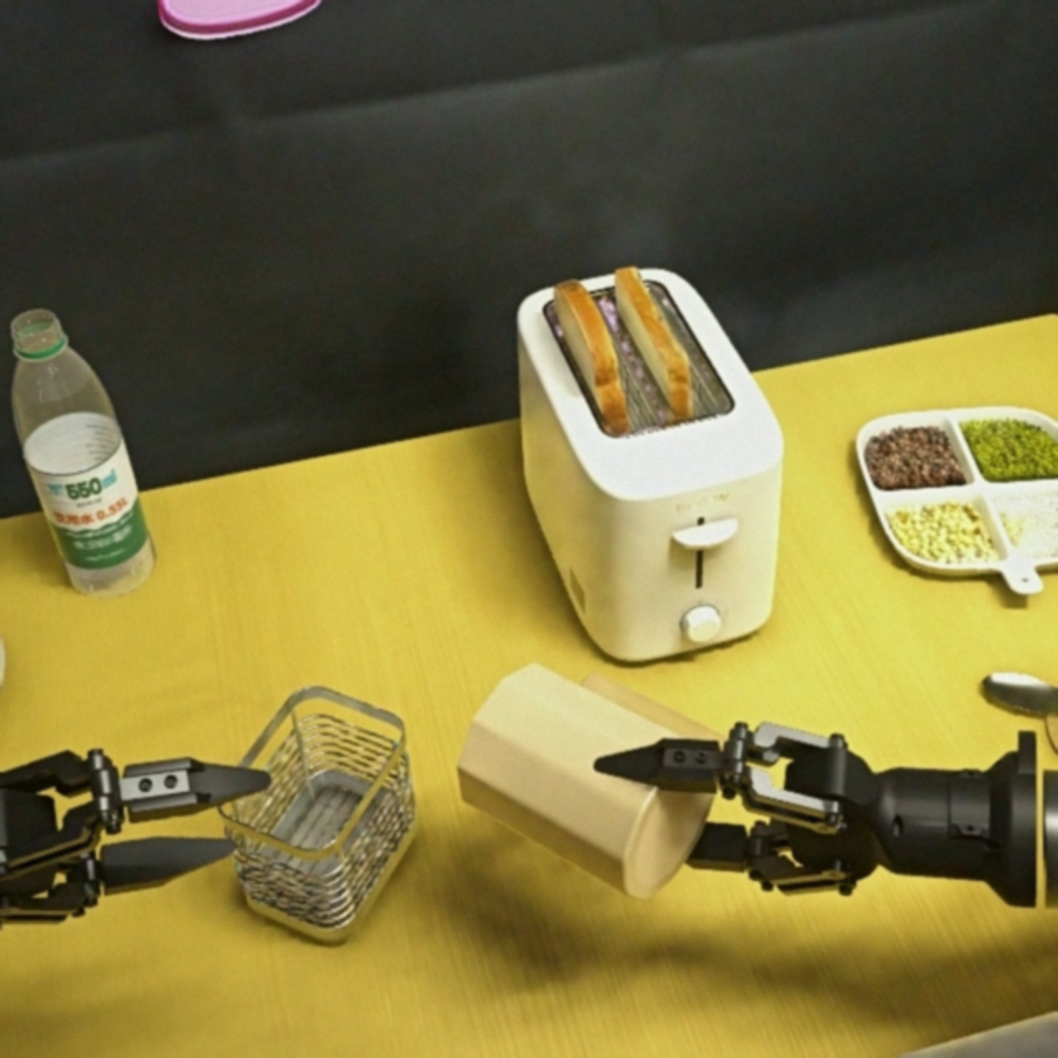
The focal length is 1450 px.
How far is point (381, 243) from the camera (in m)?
1.149
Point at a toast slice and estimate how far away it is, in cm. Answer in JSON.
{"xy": [574, 311], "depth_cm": 91.8}
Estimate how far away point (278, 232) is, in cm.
110.2
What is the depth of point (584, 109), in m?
1.134
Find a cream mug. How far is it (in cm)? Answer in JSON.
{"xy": [549, 779], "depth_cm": 68.9}
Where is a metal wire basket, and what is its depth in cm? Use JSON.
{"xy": [344, 845], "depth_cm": 88.1}
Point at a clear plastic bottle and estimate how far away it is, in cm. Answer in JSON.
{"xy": [58, 425], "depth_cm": 92.5}
